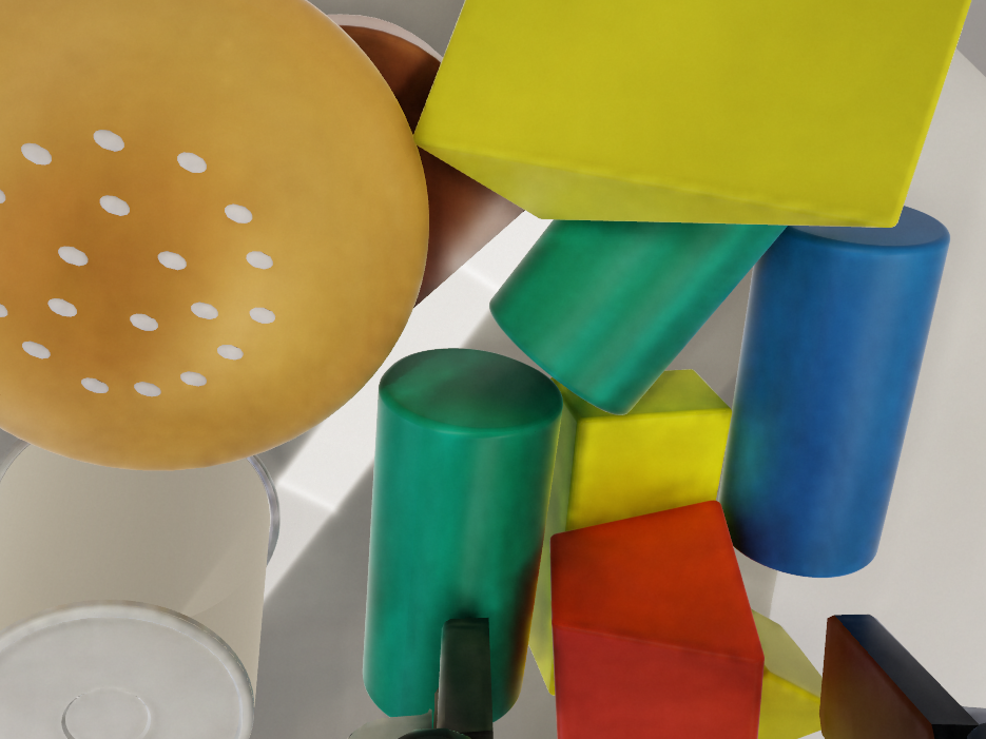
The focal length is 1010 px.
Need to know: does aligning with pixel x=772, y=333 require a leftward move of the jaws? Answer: No.
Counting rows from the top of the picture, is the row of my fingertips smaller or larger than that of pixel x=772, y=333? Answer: Larger.
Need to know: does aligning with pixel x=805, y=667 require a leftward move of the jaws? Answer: No.
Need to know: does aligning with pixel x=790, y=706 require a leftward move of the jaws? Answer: No.
